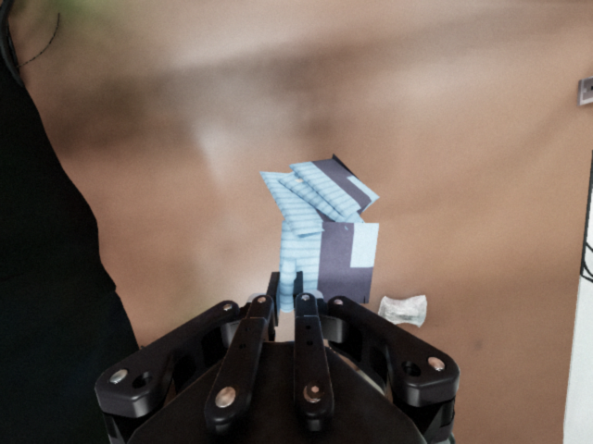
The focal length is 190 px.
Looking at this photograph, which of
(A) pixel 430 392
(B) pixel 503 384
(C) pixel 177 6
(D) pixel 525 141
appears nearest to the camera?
(A) pixel 430 392

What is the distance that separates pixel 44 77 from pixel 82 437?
744 mm

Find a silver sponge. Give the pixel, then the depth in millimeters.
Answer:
(394,314), 494 millimeters

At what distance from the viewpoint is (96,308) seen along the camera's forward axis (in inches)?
17.75

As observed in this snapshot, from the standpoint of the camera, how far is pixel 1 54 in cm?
37.3

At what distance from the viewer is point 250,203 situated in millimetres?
459

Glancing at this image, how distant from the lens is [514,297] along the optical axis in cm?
52.1

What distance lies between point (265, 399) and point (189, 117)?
0.51 meters

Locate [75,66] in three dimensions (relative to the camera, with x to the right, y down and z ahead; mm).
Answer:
(-455, -321, 396)

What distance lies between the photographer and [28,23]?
380mm

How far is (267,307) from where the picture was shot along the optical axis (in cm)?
10.5

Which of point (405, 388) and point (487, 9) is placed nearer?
point (405, 388)

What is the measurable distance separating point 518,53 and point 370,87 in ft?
1.02

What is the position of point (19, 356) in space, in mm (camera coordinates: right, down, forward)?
(-467, 228, 325)

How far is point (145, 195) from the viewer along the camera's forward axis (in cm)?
44.9

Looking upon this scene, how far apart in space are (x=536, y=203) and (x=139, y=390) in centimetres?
76.0

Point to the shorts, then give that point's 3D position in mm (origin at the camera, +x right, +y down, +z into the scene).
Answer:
(322,256), at (22, 29, 160)

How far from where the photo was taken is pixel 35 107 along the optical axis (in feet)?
1.34

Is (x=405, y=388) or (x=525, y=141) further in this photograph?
(x=525, y=141)
